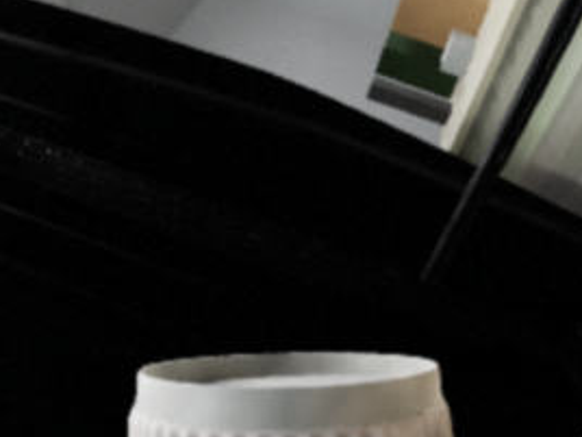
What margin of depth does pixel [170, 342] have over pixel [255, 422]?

1.72 metres

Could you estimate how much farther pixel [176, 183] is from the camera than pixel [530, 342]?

0.30 metres

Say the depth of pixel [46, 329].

1.79 metres

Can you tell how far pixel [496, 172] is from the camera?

1.39 metres

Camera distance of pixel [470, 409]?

1.88 metres

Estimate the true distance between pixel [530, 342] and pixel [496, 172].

0.51 metres

